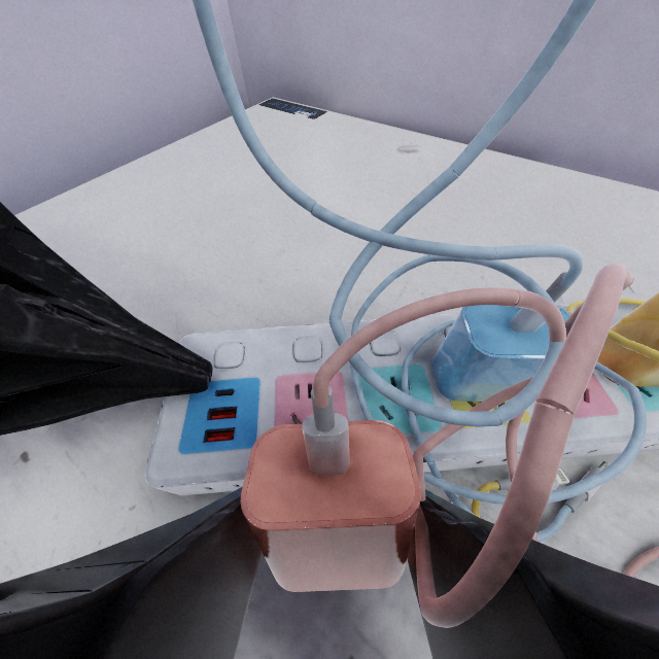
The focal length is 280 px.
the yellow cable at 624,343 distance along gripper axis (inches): 1.1
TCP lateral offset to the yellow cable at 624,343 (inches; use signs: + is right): 4.2
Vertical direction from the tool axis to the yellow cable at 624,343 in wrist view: up
